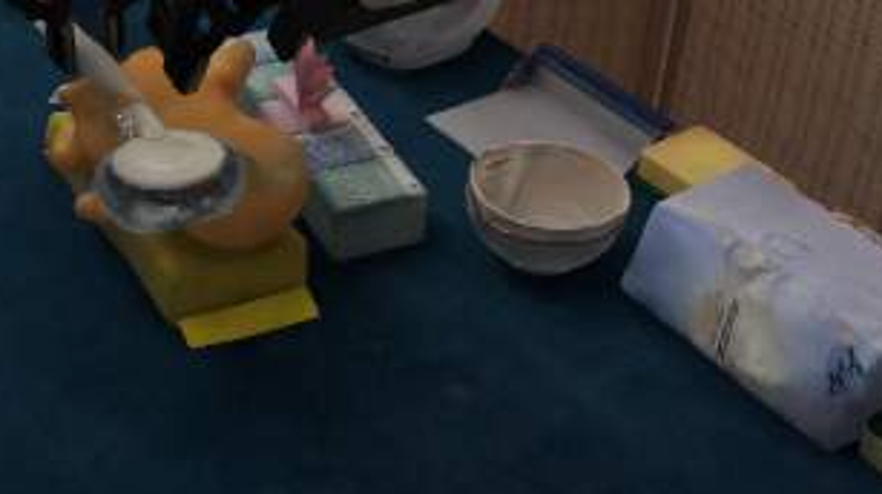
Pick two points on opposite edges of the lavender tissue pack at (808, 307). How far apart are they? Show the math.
True span ~ 13.4 cm
Opposite edges: (747, 389), (862, 235)
Apparent span = sqrt((862 - 747)**2 + (389 - 235)**2) = 192 px
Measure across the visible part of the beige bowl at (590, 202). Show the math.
True span ~ 11.3 cm
Opposite edges: (474, 190), (628, 190)
Apparent span = 628 - 474 = 154 px
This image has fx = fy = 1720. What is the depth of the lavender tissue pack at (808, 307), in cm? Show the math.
Depth = focal length * true span / apparent span = 1720 * 13.4 / 192 = 120.0 cm
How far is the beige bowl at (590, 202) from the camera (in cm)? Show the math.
Depth = focal length * true span / apparent span = 1720 * 11.3 / 154 = 126.2 cm
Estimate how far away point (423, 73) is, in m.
1.51
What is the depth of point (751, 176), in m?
1.24
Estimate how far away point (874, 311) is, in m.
1.10
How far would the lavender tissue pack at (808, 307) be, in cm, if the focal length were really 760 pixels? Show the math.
Depth = focal length * true span / apparent span = 760 * 13.4 / 192 = 53.0 cm
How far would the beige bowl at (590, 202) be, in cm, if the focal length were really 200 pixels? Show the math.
Depth = focal length * true span / apparent span = 200 * 11.3 / 154 = 14.7 cm
